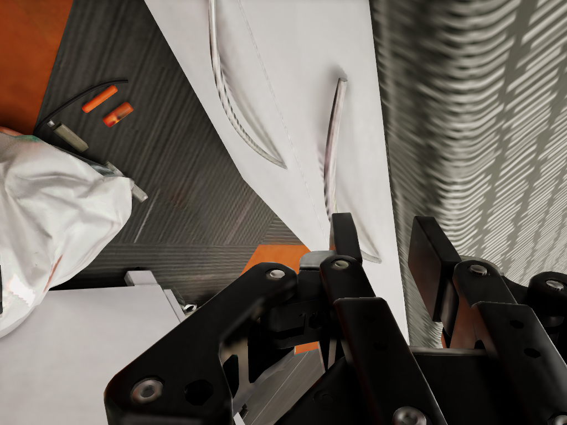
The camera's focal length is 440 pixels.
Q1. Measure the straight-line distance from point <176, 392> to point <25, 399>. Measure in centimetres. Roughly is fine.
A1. 69 cm

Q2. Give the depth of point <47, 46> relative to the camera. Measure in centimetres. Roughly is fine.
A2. 61 cm

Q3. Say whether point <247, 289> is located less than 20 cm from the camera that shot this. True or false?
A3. true

